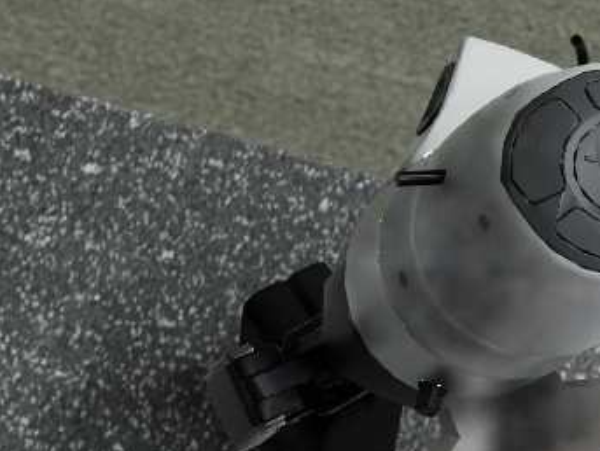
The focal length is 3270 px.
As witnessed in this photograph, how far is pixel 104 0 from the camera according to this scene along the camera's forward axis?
8.303 feet

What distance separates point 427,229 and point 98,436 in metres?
0.333

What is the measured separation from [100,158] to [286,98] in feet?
3.483

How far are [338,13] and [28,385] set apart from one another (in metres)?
1.196

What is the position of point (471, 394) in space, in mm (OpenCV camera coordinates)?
(61, 60, 1165)

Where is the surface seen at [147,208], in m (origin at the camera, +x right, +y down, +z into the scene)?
(-0.067, -0.007, 1.435)

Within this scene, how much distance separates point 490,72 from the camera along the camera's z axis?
3.893 ft

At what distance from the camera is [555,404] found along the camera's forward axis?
1186 mm

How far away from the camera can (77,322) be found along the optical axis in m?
1.403

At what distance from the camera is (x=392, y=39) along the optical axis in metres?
2.542

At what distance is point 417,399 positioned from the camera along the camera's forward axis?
1161mm

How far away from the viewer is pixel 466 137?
3.490ft

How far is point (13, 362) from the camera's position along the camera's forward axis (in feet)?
4.558

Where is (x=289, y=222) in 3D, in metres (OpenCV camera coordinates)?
(-0.005, -0.001, 1.440)

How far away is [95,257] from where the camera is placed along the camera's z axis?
4.658 ft

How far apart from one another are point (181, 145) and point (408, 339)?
33.7 cm
